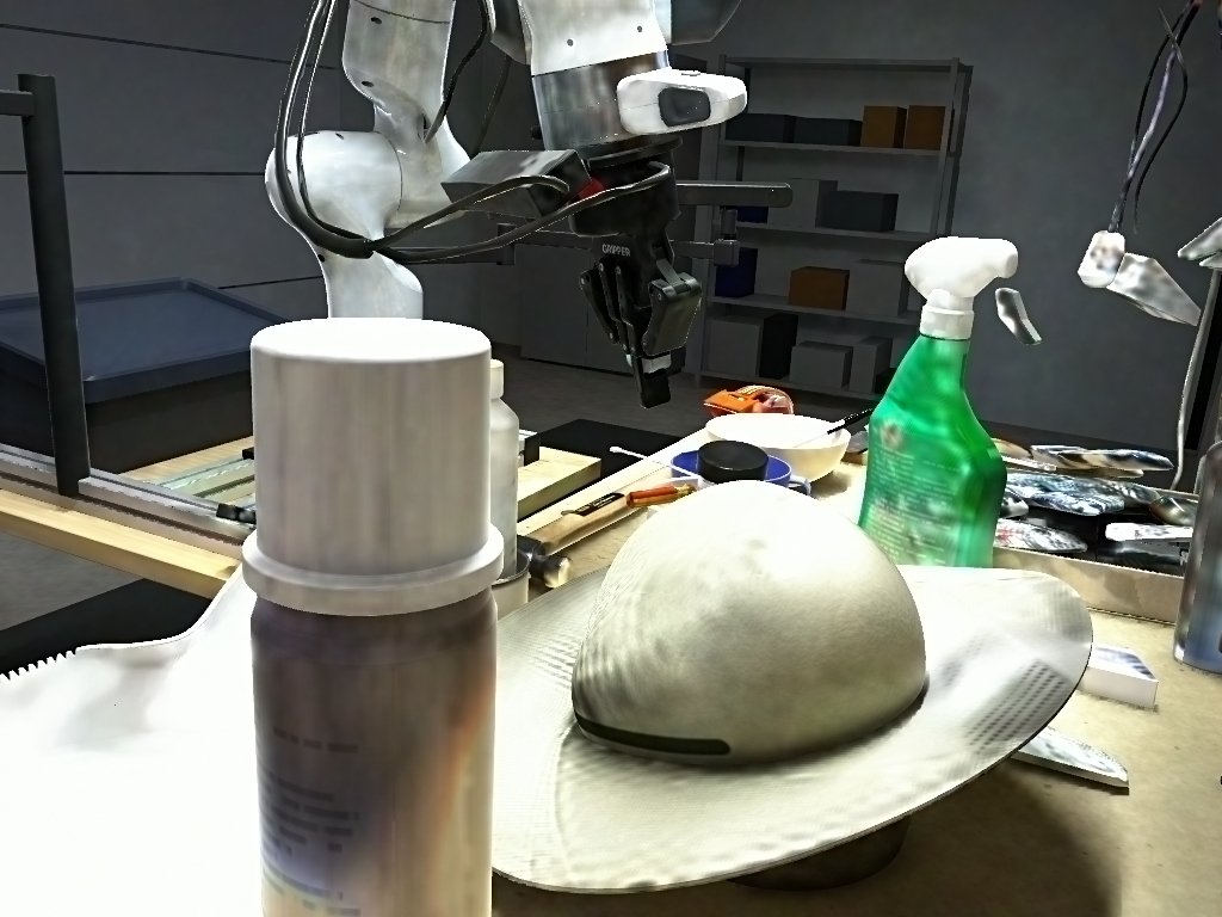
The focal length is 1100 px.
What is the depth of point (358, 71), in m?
1.167
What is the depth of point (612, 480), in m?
1.083
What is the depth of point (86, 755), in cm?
55.9
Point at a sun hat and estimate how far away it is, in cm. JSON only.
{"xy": [674, 683], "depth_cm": 46.7}
